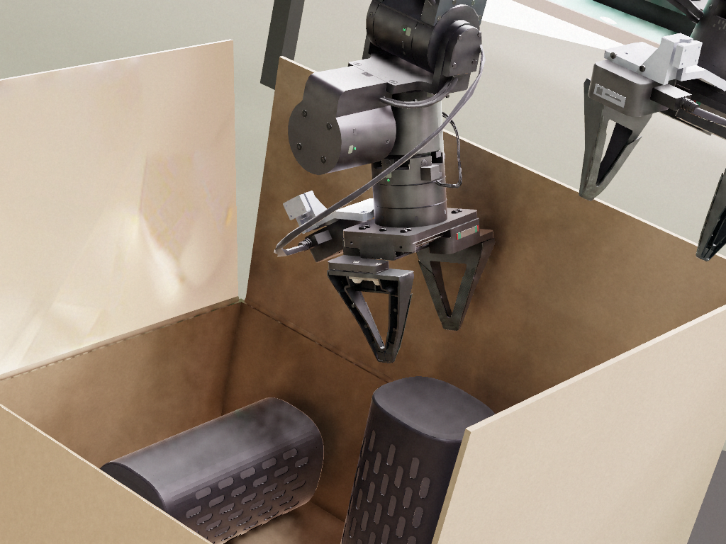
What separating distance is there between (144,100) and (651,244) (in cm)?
45.6

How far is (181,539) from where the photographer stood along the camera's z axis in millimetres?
1199

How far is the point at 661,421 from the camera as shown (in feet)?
4.18

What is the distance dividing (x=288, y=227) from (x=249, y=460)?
8.54 inches

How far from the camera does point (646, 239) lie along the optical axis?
1398 millimetres

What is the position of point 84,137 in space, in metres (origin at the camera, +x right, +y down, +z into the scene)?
(-0.231, -0.111, 1.511)

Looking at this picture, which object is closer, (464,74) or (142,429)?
(464,74)

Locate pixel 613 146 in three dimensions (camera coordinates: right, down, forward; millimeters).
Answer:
(175, -87, 1275)

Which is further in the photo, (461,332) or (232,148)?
(232,148)

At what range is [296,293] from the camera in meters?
1.66

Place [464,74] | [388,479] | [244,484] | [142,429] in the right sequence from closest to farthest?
1. [464,74]
2. [388,479]
3. [244,484]
4. [142,429]

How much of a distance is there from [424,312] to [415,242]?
19.6 centimetres

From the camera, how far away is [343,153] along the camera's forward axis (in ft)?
4.36

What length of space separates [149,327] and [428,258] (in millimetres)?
277

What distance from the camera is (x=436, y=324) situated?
1.56 meters

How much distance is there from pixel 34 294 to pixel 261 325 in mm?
262

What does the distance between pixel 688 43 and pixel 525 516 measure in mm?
315

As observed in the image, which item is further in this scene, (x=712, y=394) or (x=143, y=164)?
(x=143, y=164)

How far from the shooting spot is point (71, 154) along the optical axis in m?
1.50

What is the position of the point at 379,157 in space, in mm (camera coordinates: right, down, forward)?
(12, -86, 1369)

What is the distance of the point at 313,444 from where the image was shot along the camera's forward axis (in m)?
1.63

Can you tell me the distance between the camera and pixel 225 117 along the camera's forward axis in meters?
1.64

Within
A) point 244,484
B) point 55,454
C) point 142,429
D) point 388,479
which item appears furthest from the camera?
point 142,429
